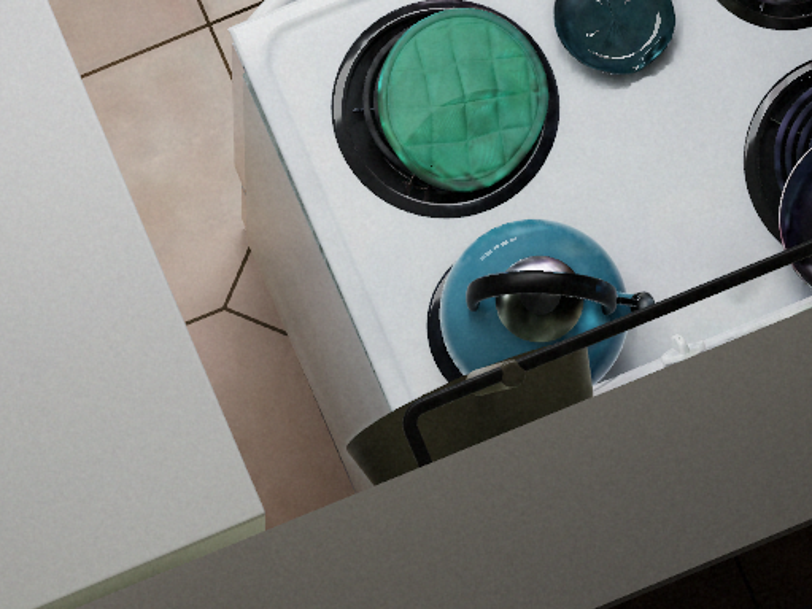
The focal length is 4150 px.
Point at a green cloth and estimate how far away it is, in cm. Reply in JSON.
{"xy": [461, 81], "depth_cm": 449.4}
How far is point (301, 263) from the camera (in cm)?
478.4
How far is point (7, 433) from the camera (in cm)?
364.1
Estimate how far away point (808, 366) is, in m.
3.18
